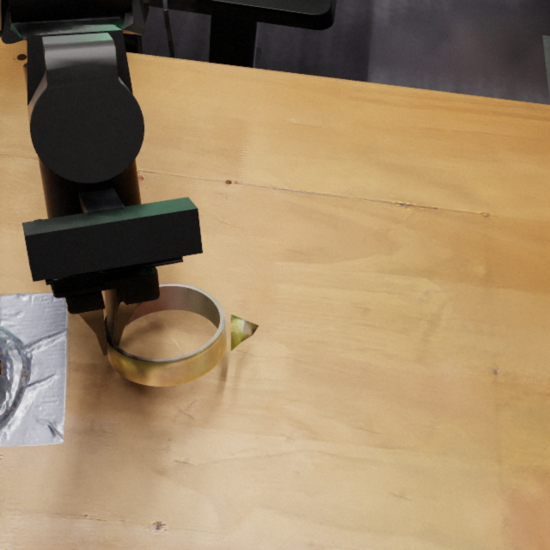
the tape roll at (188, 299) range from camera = 0.75 meters
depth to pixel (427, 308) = 0.79 meters
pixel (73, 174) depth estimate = 0.53 meters
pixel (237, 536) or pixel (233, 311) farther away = Pixel (233, 311)
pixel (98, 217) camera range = 0.55 meters
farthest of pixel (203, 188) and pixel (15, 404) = Pixel (203, 188)
